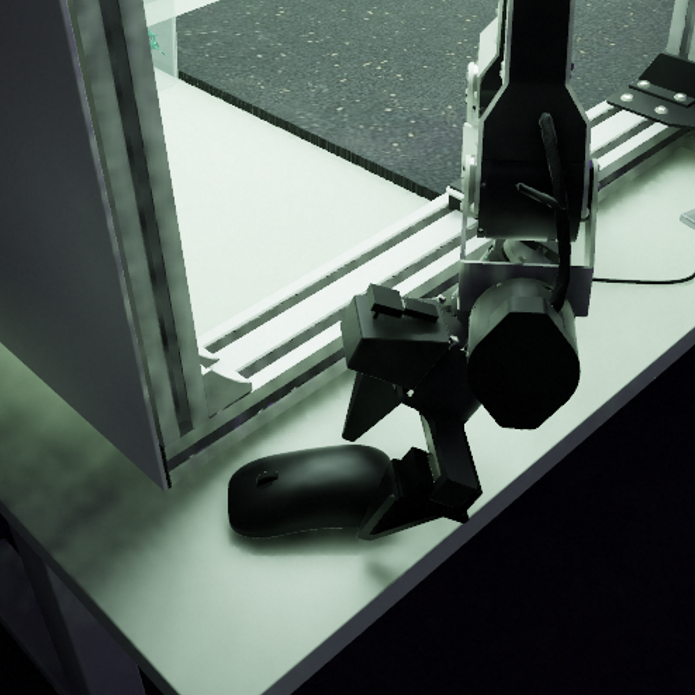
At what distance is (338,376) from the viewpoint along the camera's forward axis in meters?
0.787

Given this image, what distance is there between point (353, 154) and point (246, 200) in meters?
0.128

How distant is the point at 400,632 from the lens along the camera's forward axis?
4.818ft

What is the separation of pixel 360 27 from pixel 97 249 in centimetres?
80.6

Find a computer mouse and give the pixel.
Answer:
[294, 476]

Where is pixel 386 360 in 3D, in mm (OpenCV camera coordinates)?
(23, 8, 581)

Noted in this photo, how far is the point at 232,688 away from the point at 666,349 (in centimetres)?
43.9

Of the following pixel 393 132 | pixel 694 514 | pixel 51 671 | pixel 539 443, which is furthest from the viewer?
pixel 694 514

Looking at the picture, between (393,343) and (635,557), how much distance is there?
1.125m

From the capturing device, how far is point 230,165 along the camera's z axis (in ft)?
3.428

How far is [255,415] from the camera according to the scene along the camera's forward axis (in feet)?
2.408

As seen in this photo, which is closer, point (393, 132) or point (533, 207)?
point (533, 207)

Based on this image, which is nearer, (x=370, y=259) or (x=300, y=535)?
(x=300, y=535)

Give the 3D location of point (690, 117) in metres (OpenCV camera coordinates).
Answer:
(0.348, -0.234, 1.006)

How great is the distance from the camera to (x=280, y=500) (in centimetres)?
65.4

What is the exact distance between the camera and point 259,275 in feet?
2.930

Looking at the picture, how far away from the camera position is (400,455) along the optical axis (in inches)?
28.35

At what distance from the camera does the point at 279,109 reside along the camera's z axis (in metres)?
1.112
